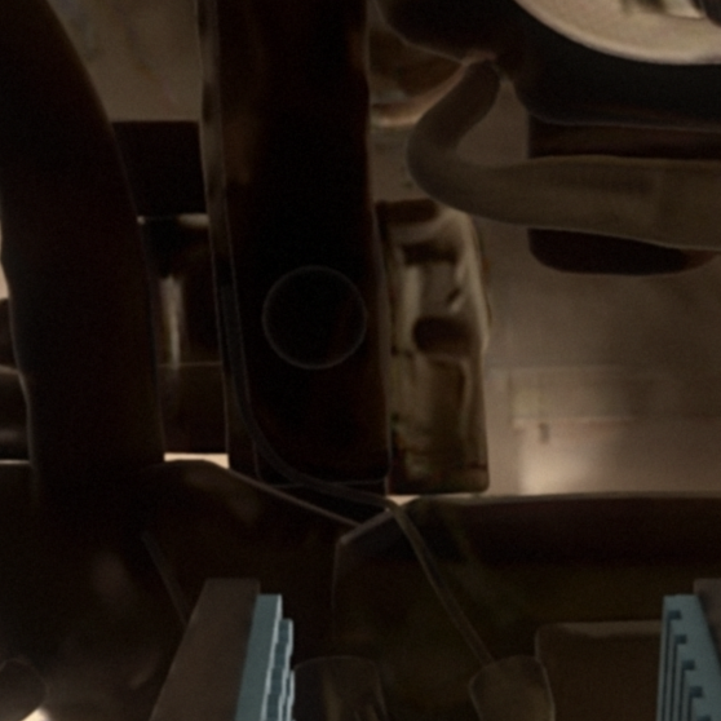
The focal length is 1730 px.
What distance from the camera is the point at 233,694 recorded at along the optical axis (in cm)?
13.9

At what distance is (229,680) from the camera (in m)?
0.141

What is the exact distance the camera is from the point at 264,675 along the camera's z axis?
0.144 metres

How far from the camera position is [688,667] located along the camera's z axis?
145 millimetres
